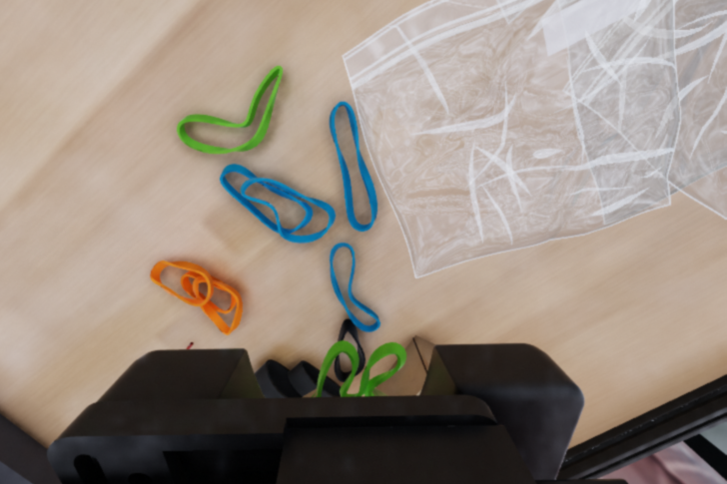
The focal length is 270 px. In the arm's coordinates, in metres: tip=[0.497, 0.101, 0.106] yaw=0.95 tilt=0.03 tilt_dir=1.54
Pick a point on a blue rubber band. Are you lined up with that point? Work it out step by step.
Blue rubber band: pixel (336, 288)
Going straight down, the gripper lands at: (341, 314)
Gap right in the image ≈ -0.004 m
Gap up in the image ≈ 0.026 m
Image right, in the arm's axes = (cos(yaw), sin(yaw)) = (cos(0.95), sin(0.95)) = (0.582, 0.813)
Image up, in the arm's axes = (-sin(yaw), cos(yaw)) = (-0.813, 0.582)
Move = gap right × image right + gap up × image up = -0.004 × (0.582, 0.813) + 0.026 × (-0.813, 0.582) = (-0.023, 0.012) m
Target = tip + move = (0.497, 0.101) + (-0.023, 0.012) = (0.474, 0.113) m
Distance to move = √((-0.023)² + 0.012²) = 0.026 m
Lined up (within 0.02 m)? 0.026 ≥ 0.02, so no
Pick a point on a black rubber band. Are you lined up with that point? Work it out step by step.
Black rubber band: pixel (351, 329)
Going straight down, the gripper lands at: (341, 314)
Gap right in the image ≈ 0.007 m
Gap up in the image ≈ -0.006 m
Image right, in the arm's axes = (cos(yaw), sin(yaw)) = (cos(0.95), sin(0.95)) = (0.582, 0.813)
Image up, in the arm's axes = (-sin(yaw), cos(yaw)) = (-0.813, 0.582)
Move = gap right × image right + gap up × image up = 0.007 × (0.582, 0.813) + (-0.006) × (-0.813, 0.582) = (0.009, 0.002) m
Target = tip + move = (0.497, 0.101) + (0.009, 0.002) = (0.506, 0.103) m
Distance to move = √(0.009² + 0.002²) = 0.009 m
Lined up (within 0.02 m)? 0.009 < 0.02, so yes
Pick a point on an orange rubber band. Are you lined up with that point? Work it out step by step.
Orange rubber band: pixel (207, 276)
Going straight down, the gripper lands at: (341, 314)
Gap right in the image ≈ -0.091 m
Gap up in the image ≈ 0.044 m
Image right, in the arm's axes = (cos(yaw), sin(yaw)) = (cos(0.95), sin(0.95)) = (0.582, 0.813)
Image up, in the arm's axes = (-sin(yaw), cos(yaw)) = (-0.813, 0.582)
Move = gap right × image right + gap up × image up = -0.091 × (0.582, 0.813) + 0.044 × (-0.813, 0.582) = (-0.089, -0.048) m
Target = tip + move = (0.497, 0.101) + (-0.089, -0.048) = (0.408, 0.053) m
Distance to move = √((-0.089)² + (-0.048)²) = 0.101 m
Lined up (within 0.02 m)? 0.101 ≥ 0.02, so no
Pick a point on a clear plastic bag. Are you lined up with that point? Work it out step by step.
Clear plastic bag: pixel (540, 53)
Going straight down, the gripper lands at: (341, 314)
Gap right in the image ≈ 0.103 m
Gap up in the image ≈ 0.168 m
Image right, in the arm's axes = (cos(yaw), sin(yaw)) = (cos(0.95), sin(0.95)) = (0.582, 0.813)
Image up, in the arm's axes = (-sin(yaw), cos(yaw)) = (-0.813, 0.582)
Move = gap right × image right + gap up × image up = 0.103 × (0.582, 0.813) + 0.168 × (-0.813, 0.582) = (-0.077, 0.182) m
Target = tip + move = (0.497, 0.101) + (-0.077, 0.182) = (0.420, 0.283) m
Distance to move = √((-0.077)² + 0.182²) = 0.198 m
Lined up (within 0.02 m)? 0.198 ≥ 0.02, so no
